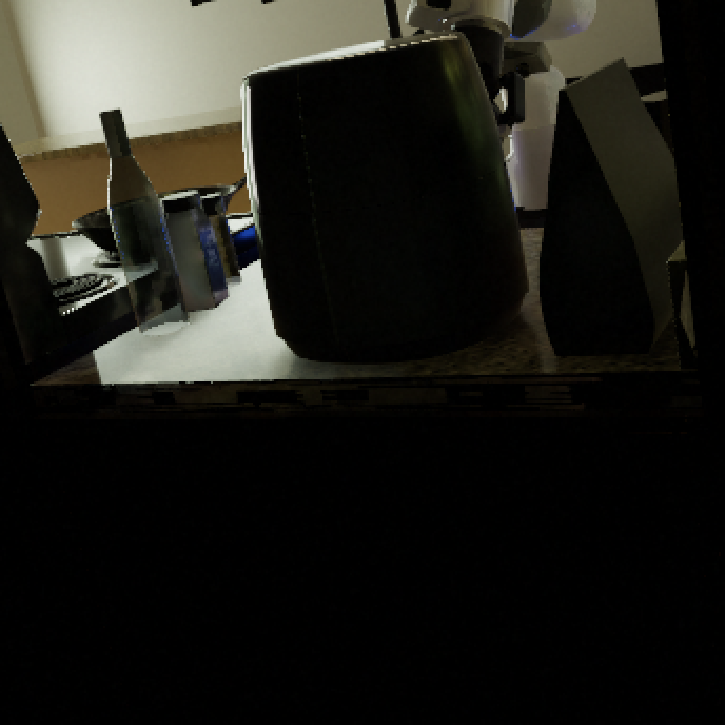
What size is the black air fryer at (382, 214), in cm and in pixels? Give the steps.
Physical span ≈ 32.2 cm
Opposite edges: (355, 46), (407, 362)
Span in pixels = sqrt((407 - 355)^2 + (362 - 46)^2) = 320 px
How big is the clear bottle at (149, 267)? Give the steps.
Physical span ≈ 23.8 cm
Opposite edges: (121, 156), (166, 334)
Span in pixels = sqrt((166 - 121)^2 + (334 - 156)^2) = 184 px
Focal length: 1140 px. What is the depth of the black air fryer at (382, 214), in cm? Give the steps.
Distance from the camera = focal length * physical span / span in pixels = 1140 * 32.2 / 320 = 114.7 cm
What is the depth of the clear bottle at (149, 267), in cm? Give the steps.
Distance from the camera = focal length * physical span / span in pixels = 1140 * 23.8 / 184 = 147.5 cm
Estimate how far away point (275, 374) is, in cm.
125.8
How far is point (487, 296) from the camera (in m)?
1.19
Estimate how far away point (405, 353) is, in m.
1.19
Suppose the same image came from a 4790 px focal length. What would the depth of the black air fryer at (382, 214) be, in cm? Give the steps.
Distance from the camera = focal length * physical span / span in pixels = 4790 * 32.2 / 320 = 482.0 cm
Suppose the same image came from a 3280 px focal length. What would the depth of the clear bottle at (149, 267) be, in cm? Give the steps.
Distance from the camera = focal length * physical span / span in pixels = 3280 * 23.8 / 184 = 424.3 cm
